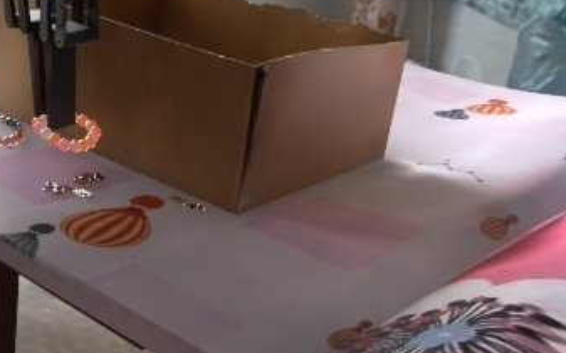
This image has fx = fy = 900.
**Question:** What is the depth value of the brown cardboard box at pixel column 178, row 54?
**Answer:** 0.663 meters

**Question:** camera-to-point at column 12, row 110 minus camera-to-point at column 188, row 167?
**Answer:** 0.118 meters

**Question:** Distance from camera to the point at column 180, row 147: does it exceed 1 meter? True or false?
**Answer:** False

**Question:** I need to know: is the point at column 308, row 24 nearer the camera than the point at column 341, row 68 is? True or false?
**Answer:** False

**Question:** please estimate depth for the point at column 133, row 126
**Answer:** 0.711 meters

